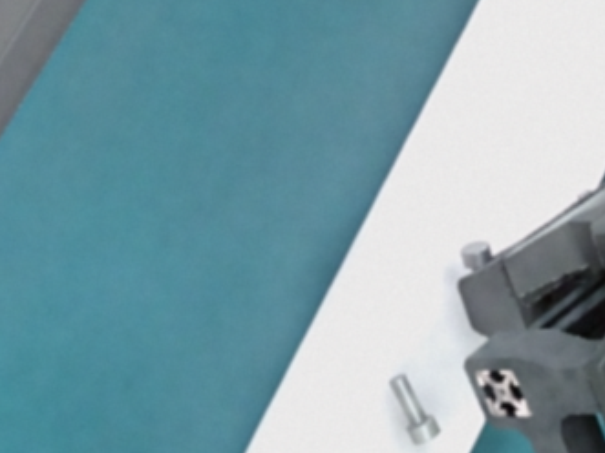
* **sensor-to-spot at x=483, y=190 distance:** 689 mm
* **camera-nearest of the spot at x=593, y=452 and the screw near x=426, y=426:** The spot at x=593, y=452
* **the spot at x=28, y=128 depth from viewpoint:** 624 mm
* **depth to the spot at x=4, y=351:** 618 mm
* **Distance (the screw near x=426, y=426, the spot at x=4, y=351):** 100 mm
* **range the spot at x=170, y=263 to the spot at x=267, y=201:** 31 mm
